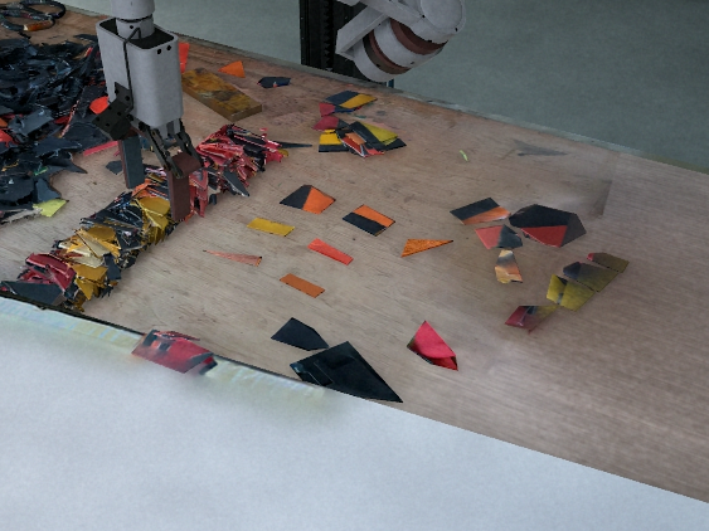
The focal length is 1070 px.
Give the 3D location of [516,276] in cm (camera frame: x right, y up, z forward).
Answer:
(18.3, -1.2, 121.2)

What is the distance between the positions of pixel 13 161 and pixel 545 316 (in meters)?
0.70

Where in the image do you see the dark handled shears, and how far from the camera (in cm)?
(42,24), 173.8 cm

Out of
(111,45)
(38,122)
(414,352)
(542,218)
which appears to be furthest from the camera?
(38,122)

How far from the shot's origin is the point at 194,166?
103.5cm

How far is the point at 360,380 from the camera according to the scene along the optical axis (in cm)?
107.3

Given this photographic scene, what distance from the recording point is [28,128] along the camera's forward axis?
142.1 centimetres

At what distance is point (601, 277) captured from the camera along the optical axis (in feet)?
3.97

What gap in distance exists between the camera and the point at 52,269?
3.816ft

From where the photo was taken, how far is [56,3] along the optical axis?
1.81 m

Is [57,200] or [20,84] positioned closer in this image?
[57,200]

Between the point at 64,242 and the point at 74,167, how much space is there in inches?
8.54

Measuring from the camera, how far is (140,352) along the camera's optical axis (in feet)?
3.39

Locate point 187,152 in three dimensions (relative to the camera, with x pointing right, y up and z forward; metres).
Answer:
(-0.166, 0.112, 1.051)

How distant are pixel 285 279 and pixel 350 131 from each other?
0.34 meters

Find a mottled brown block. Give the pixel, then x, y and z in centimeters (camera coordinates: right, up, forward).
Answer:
(221, 97), at (-19.2, 24.2, 153.2)

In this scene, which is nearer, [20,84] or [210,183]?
[210,183]

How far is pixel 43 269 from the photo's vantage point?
116.5 cm

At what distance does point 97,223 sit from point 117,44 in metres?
0.30
